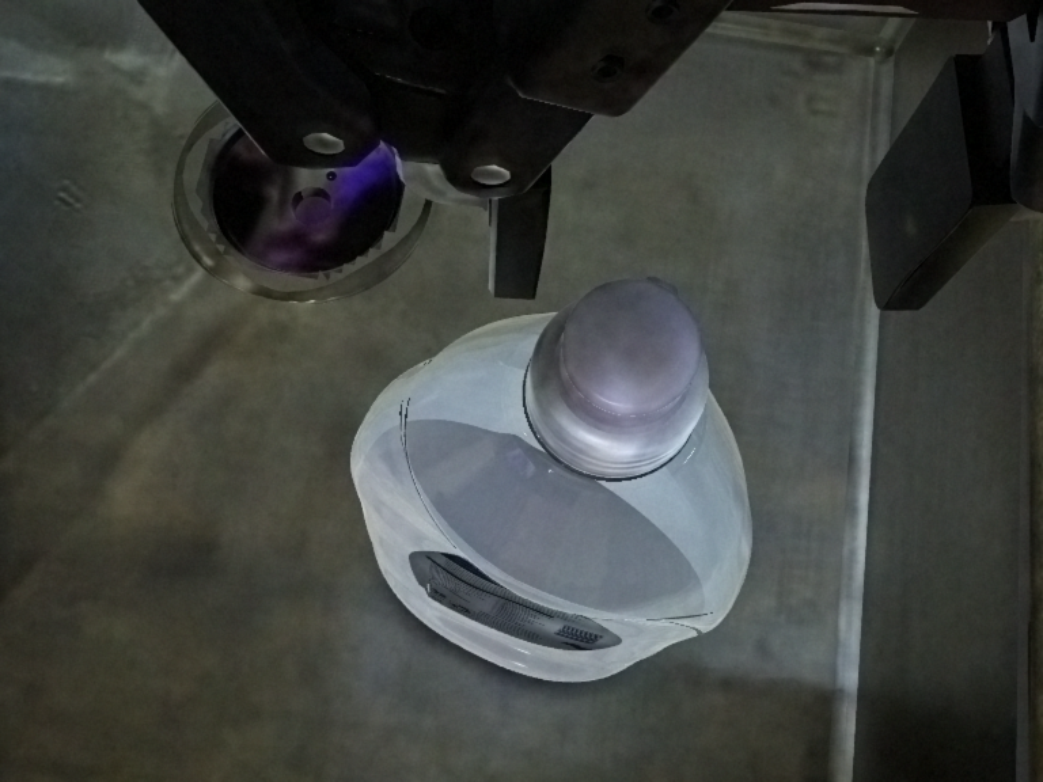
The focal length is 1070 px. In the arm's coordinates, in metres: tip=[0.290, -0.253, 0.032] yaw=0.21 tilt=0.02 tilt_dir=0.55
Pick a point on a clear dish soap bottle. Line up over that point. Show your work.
Clear dish soap bottle: at (432, 451)
Going straight down, the gripper lands at: (660, 333)
Gap right in the image: about -0.044 m
Gap up in the image: about -0.017 m
Image right, in the arm's axes = (cos(yaw), sin(yaw)) = (cos(0.21), sin(0.21)) = (0.978, 0.208)
Image up, in the arm's axes = (-sin(yaw), cos(yaw)) = (-0.208, 0.978)
Move = gap right * image right + gap up * image up = -0.044 * (0.978, 0.208) + (-0.017) * (-0.208, 0.978) = (-0.039, -0.026) m
Goal = tip + move = (0.290, -0.253) + (-0.039, -0.026) = (0.251, -0.279) m
Distance to move = sqrt((-0.039)^2 + (-0.026)^2) = 0.047 m
Lined up before the move (within 0.02 m)? 0.047 >= 0.02, so no
